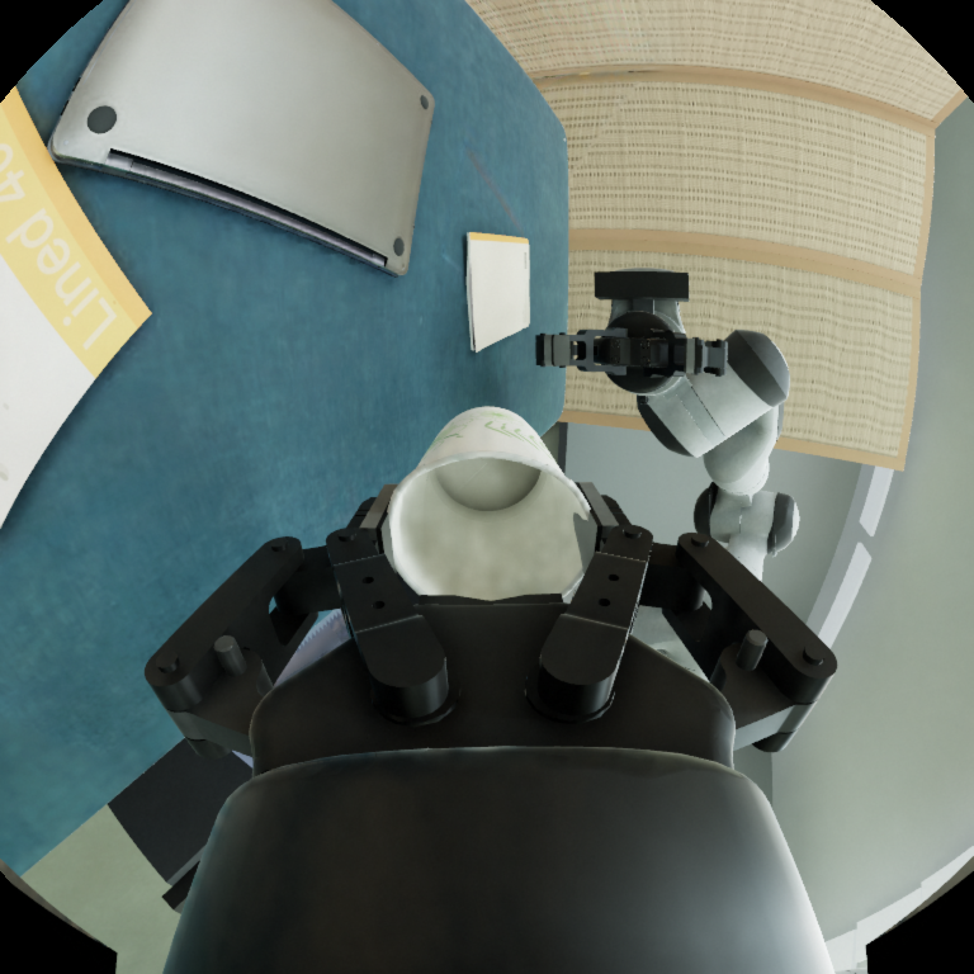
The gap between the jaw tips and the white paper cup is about 5.8 centimeters.
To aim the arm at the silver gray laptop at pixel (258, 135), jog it 13.6 centimeters to the left and 19.6 centimeters up.
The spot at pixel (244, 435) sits 23.8 centimeters from the camera.
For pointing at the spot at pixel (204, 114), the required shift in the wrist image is up.
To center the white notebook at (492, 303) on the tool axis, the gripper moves 0.8 centimeters to the right and 8.8 centimeters up.
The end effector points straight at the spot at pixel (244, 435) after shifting 15.3 centimeters to the left and 0.6 centimeters up.
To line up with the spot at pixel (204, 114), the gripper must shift left.
